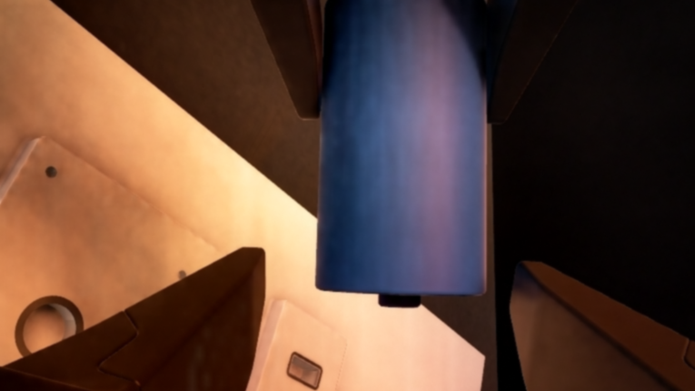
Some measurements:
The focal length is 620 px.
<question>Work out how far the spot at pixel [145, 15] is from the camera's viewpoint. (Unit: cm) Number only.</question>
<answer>25.9</answer>
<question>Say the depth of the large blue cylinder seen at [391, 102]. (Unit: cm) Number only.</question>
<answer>10.8</answer>
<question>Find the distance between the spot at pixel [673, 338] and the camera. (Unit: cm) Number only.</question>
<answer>7.6</answer>
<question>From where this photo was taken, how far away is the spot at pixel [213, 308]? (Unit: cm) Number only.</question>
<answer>7.9</answer>
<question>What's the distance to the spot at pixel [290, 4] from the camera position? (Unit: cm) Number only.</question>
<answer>10.5</answer>
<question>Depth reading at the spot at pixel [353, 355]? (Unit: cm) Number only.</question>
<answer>32.6</answer>
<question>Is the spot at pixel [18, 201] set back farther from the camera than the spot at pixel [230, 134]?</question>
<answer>No</answer>
